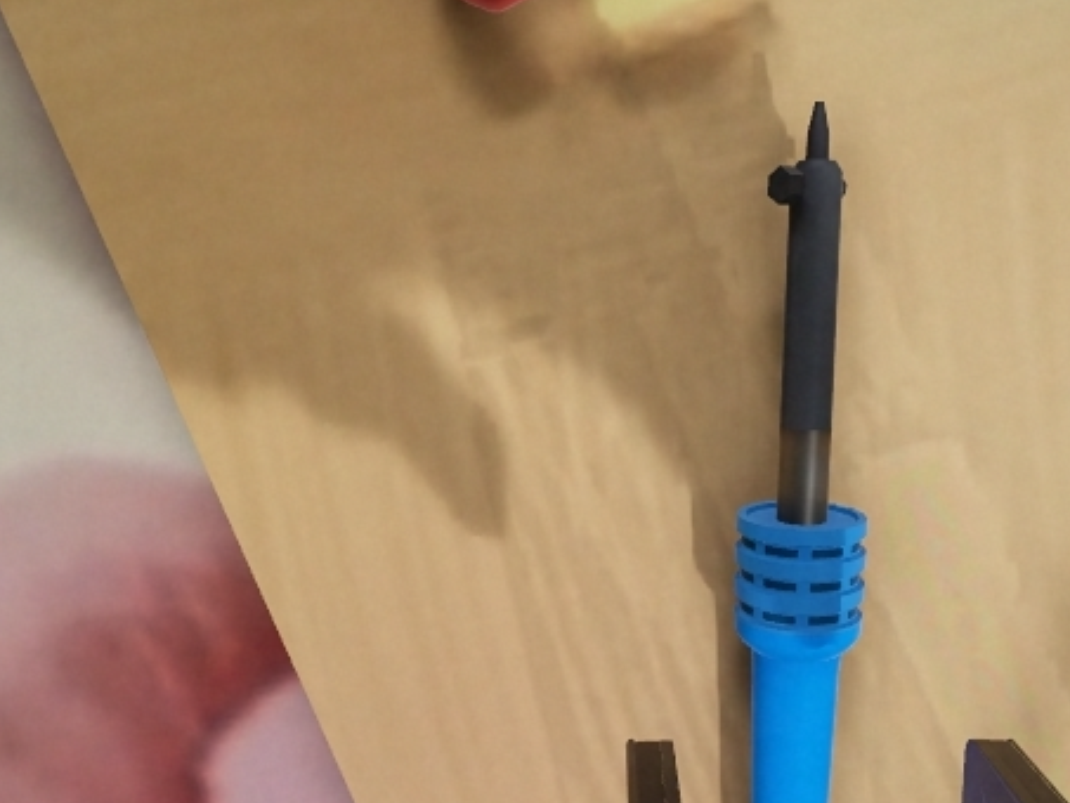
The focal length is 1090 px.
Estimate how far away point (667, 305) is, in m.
0.208
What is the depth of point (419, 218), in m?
0.206
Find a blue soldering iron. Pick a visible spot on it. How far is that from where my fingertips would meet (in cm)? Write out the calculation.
Where the fingertips would meet: at (814, 798), depth ≈ 16.4 cm
Blue soldering iron: at (775, 584), depth ≈ 19.4 cm
Ahead = object depth - fingertip depth = 19.4 - 16.4 = 3.0 cm
Right of the fingertips ≈ -0.1 cm
Down from the fingertips ≈ -3.0 cm
Total distance = √(ahead² + right² + down²) = √(3.0² + (-0.1)² + (-3.0)²) = 4.2 cm
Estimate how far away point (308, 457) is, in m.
0.214
